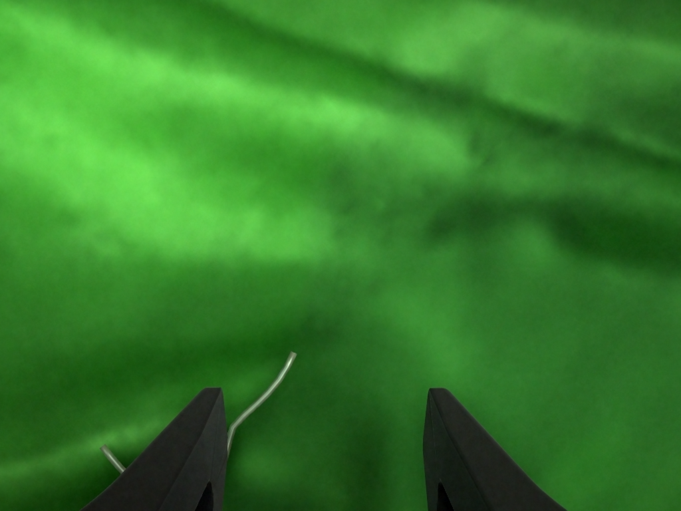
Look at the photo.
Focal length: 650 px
<question>How far are the fingers' ends from the point at column 479, row 122, in inches?</question>
<answer>2.7 in</answer>
<question>How far are the fingers' ends from the point at column 145, row 18, in inches?</question>
<answer>3.5 in</answer>
<question>How far are the fingers' ends from the point at column 348, row 140, in inches?</question>
<answer>2.3 in</answer>
